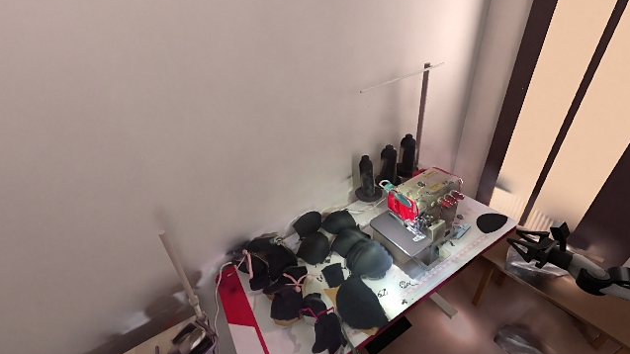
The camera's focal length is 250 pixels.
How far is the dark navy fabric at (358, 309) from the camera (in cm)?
86.9
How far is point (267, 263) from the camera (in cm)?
102.6
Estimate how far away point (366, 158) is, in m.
1.100
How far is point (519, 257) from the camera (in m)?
1.172
